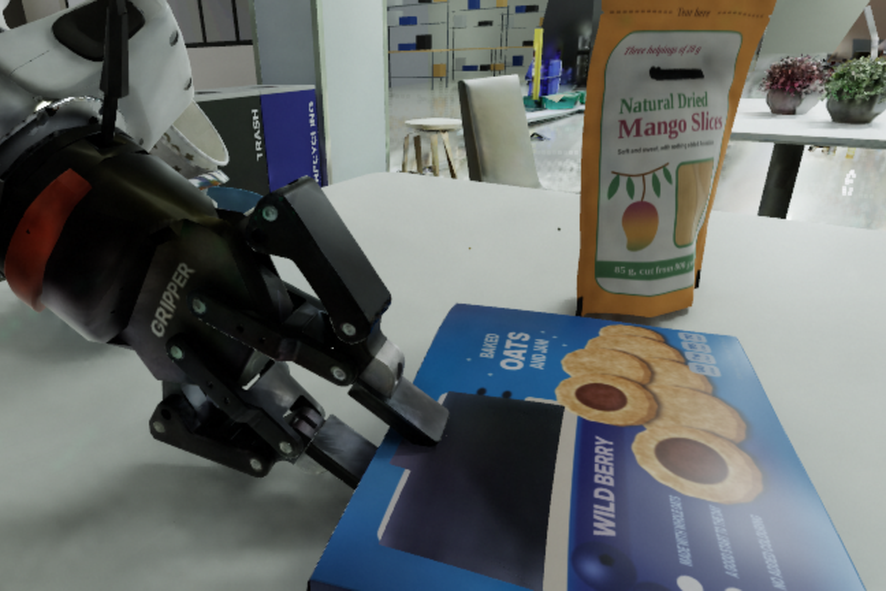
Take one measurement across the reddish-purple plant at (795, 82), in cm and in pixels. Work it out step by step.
Actual size: about 12.9 cm
Edge pixels: (795, 57), (795, 114)
Size in the image = 114 - 57 = 57 px
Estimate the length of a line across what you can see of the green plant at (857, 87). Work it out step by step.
Actual size: about 13.3 cm
Edge pixels: (857, 60), (857, 124)
Size in the image = 124 - 60 = 64 px
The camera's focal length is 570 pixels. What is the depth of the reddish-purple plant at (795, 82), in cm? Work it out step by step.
Depth = focal length * actual size / size in the image = 570 * 12.9 / 57 = 129.0 cm
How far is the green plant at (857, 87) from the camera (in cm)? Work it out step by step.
Depth = focal length * actual size / size in the image = 570 * 13.3 / 64 = 118.5 cm
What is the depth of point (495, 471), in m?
0.20
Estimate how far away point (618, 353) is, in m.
0.27
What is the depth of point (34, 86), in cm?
20.2
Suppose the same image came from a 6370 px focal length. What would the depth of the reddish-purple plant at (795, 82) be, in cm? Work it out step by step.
Depth = focal length * actual size / size in the image = 6370 * 12.9 / 57 = 1441.6 cm
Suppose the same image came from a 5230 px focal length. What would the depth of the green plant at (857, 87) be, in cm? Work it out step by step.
Depth = focal length * actual size / size in the image = 5230 * 13.3 / 64 = 1086.9 cm
